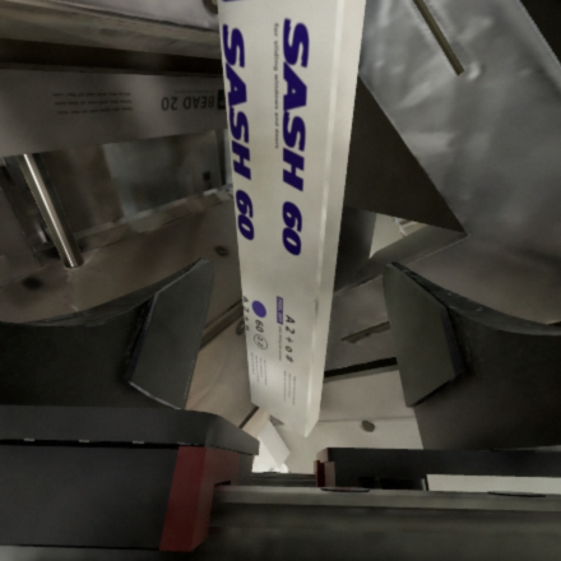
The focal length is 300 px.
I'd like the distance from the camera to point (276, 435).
Roughly 33.6cm.

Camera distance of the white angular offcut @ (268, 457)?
Roughly 33.3cm.

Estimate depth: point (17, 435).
Roughly 3.1cm.

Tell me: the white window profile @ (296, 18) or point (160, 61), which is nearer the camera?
The white window profile @ (296, 18).

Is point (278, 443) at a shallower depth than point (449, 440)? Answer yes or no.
No.

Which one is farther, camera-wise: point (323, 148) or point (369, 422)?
Point (369, 422).

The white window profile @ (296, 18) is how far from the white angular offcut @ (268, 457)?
Roughly 36.5cm.

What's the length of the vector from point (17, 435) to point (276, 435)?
Roughly 34.3cm.

